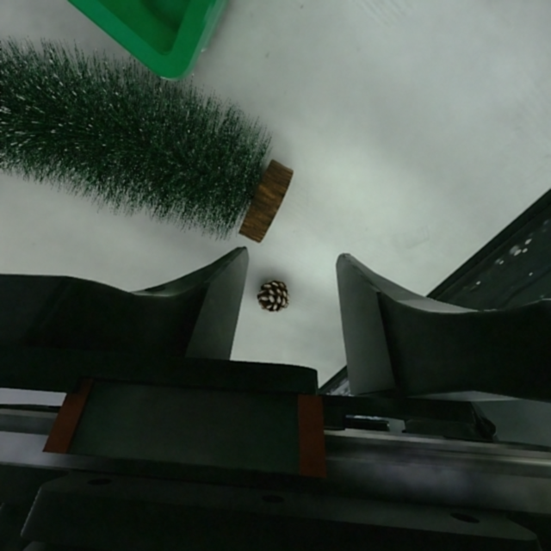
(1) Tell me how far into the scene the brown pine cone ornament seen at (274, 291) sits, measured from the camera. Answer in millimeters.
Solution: 288
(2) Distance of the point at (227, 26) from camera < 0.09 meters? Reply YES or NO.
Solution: NO
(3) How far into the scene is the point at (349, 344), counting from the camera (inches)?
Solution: 4.7
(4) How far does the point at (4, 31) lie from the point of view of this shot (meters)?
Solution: 0.189
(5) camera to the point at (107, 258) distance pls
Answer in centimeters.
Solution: 29.8
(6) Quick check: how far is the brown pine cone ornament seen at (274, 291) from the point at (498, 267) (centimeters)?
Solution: 26.9
